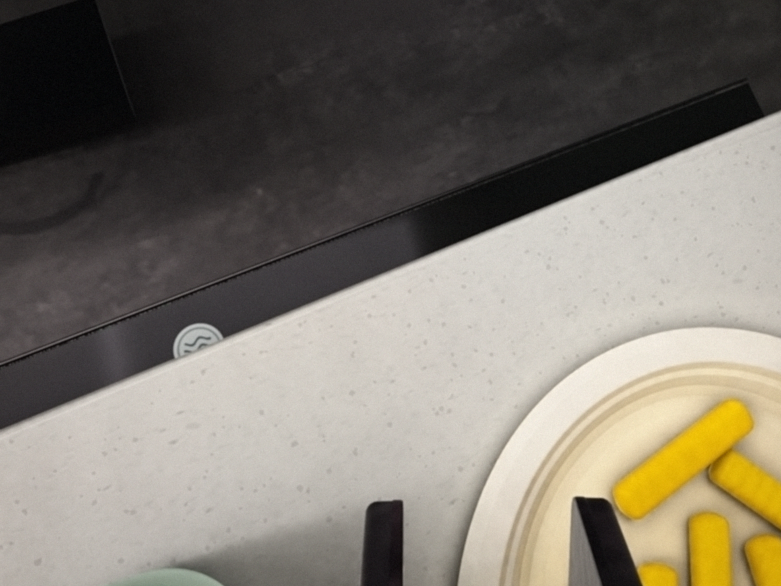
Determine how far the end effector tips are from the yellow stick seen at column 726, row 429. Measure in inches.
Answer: 6.4
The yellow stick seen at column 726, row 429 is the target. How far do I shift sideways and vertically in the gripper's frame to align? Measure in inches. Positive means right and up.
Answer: (3.5, -1.8)
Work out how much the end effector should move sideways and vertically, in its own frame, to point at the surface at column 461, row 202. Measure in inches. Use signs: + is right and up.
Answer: (0.2, 0.5)
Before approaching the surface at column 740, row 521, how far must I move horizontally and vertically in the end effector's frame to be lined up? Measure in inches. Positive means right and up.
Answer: (3.8, -3.1)
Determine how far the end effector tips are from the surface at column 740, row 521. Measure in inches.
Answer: 7.0
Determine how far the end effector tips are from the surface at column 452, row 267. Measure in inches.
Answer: 5.7
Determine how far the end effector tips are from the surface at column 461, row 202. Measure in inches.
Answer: 8.6
